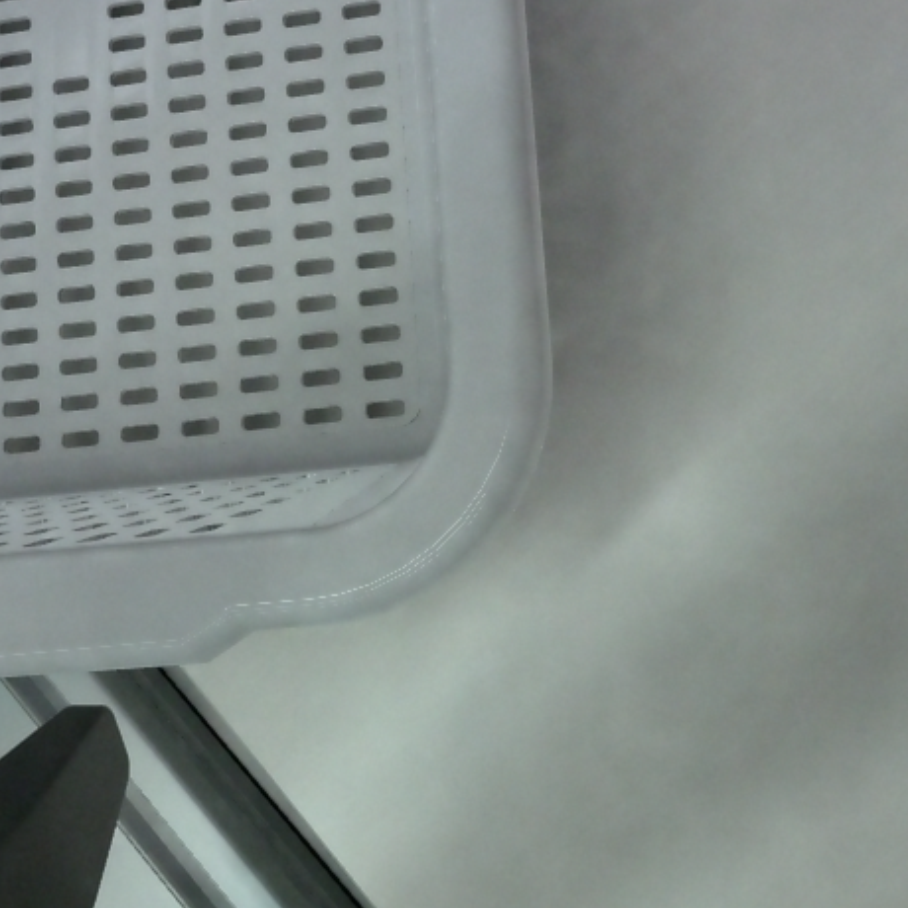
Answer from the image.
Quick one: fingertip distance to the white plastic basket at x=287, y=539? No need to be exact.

6 centimetres.

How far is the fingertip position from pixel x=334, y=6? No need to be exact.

23 centimetres.

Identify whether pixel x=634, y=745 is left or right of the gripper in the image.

Right.

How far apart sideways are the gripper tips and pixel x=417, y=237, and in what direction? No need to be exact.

Left 4 centimetres.

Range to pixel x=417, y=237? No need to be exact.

26 centimetres.

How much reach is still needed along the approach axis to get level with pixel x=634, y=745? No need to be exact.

10 centimetres.

